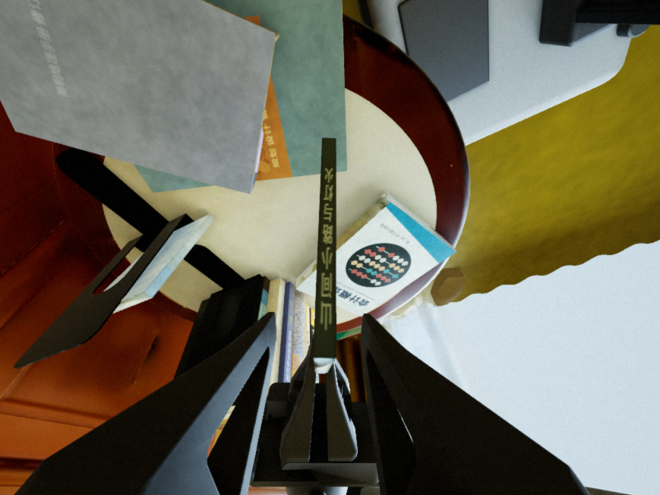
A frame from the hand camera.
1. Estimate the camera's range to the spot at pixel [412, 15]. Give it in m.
0.465 metres, roughly.
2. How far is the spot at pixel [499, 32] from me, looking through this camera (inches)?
The spot at pixel [499, 32] sits about 19.5 inches away.
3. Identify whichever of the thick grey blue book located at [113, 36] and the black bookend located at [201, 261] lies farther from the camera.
I think the black bookend.
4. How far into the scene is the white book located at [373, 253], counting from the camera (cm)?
39.9 centimetres or so.
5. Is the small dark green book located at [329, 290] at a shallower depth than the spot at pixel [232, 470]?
no
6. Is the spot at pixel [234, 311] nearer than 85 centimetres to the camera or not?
yes
